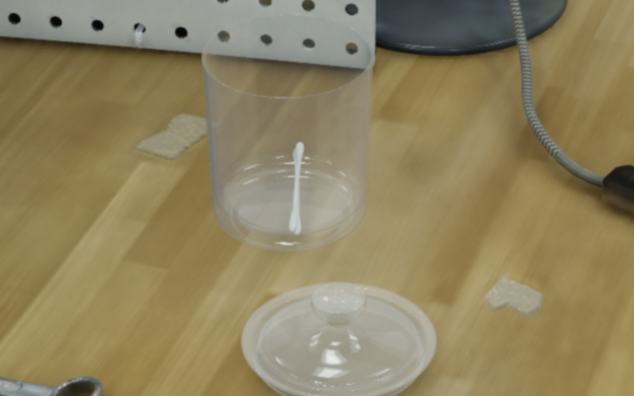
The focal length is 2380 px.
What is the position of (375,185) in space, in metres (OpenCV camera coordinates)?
(0.031, -0.007, 1.275)

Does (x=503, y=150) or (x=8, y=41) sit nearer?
(x=503, y=150)

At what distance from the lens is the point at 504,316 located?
1.174 meters

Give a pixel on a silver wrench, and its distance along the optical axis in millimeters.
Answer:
(46, 395), 1113 millimeters

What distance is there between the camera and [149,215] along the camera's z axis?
4.111 ft

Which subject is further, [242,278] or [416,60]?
[416,60]

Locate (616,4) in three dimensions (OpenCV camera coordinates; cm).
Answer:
(18.1, -11.7, 144.3)

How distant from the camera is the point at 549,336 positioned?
1159 mm

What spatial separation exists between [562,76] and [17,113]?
313mm

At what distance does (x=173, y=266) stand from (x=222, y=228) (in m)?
0.042

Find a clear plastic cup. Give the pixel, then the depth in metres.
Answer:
[271, 106], 1.167 metres

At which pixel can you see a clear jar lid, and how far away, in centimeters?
[329,331], 113.0 centimeters

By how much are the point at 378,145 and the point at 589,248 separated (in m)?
0.148

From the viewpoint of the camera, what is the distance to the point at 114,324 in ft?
3.842

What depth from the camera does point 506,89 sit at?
135.9cm

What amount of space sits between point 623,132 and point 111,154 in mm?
283

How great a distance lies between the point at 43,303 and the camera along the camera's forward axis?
1187mm

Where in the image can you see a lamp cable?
[526, 85]

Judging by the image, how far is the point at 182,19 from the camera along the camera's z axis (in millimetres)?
1382

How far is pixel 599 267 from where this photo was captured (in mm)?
1208

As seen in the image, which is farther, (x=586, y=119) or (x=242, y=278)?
(x=586, y=119)
